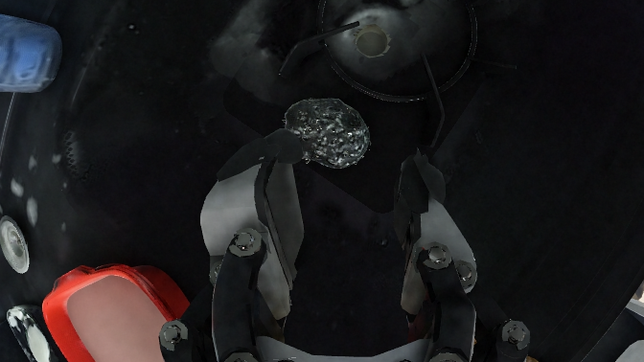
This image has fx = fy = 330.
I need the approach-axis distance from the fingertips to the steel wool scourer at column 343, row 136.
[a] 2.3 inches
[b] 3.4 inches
b
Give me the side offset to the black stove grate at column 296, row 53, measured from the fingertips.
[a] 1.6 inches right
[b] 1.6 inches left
b
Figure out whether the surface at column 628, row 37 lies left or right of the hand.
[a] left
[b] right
b
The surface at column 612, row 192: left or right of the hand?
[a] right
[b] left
a
